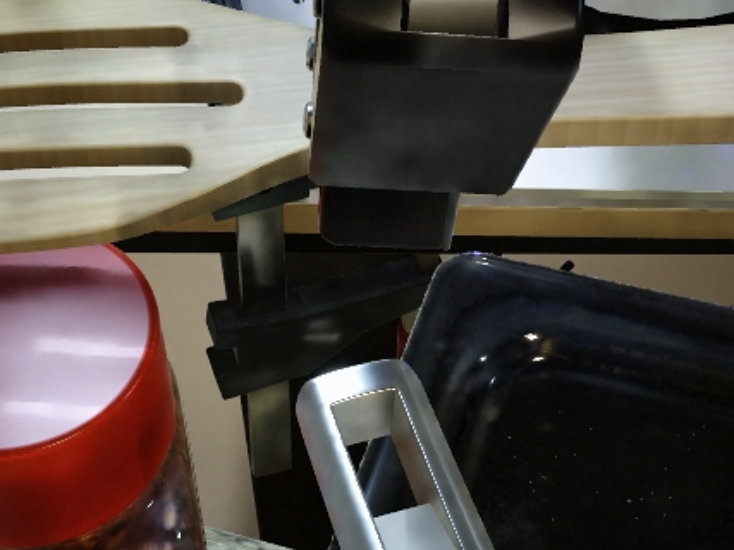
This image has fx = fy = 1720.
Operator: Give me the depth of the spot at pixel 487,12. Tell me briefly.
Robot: About 7.0 inches from the camera.
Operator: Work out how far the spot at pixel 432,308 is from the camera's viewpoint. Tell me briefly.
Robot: It's about 16.7 inches away.
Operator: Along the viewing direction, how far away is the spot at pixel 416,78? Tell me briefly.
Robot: Close to 7.1 inches.
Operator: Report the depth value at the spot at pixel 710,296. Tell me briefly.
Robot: Approximately 63.8 inches.
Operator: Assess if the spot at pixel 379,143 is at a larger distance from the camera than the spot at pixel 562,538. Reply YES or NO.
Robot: NO
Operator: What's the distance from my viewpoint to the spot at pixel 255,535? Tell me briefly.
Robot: Roughly 57.2 inches.
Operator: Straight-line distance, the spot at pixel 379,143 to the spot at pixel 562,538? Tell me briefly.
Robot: Roughly 7.9 inches.
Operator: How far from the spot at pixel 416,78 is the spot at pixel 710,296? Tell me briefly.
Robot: Around 58.0 inches.
